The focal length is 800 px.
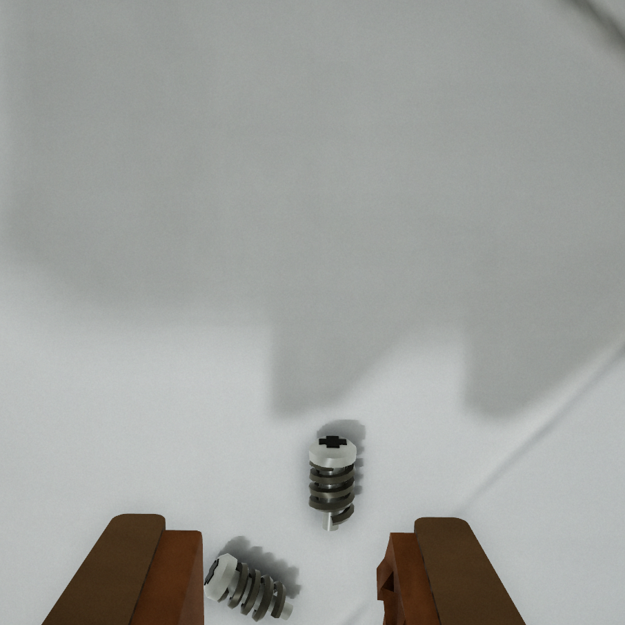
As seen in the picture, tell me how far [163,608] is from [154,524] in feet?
0.036

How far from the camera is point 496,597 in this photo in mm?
54

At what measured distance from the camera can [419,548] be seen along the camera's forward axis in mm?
61

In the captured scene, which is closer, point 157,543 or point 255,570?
point 157,543

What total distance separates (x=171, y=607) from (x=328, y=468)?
3.8 cm

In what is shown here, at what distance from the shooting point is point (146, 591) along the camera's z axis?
0.055m

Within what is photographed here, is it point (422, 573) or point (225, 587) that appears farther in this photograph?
point (225, 587)

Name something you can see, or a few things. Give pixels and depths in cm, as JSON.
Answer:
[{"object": "small screw", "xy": [252, 594], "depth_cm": 9.4}]

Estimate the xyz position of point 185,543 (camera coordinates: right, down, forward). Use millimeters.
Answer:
(-10, 18, 61)

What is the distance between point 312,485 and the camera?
0.304 ft

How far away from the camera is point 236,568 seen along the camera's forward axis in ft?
0.318

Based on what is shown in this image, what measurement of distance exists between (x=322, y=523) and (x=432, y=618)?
42mm

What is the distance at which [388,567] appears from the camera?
0.204 ft

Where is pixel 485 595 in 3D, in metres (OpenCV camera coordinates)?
(0.012, 0.019, 0.054)

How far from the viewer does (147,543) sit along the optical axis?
0.060 meters

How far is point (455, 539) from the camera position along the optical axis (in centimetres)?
6.2

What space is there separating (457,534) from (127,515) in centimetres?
2.6
